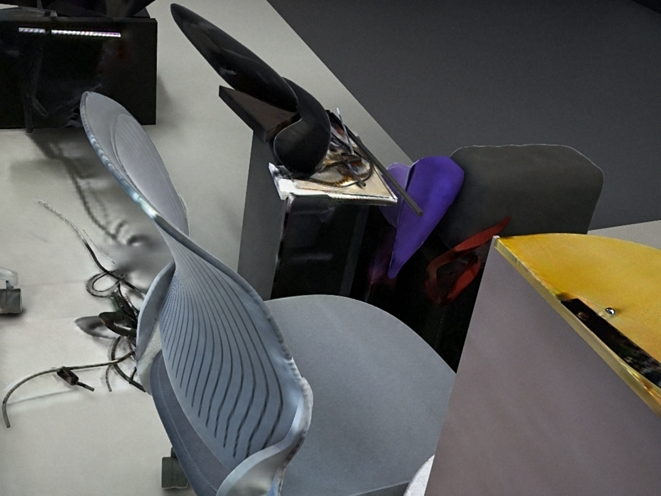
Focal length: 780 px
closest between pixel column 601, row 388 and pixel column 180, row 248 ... pixel column 601, row 388
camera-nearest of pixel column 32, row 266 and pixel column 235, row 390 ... pixel column 235, row 390
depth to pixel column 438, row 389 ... 125.6 centimeters
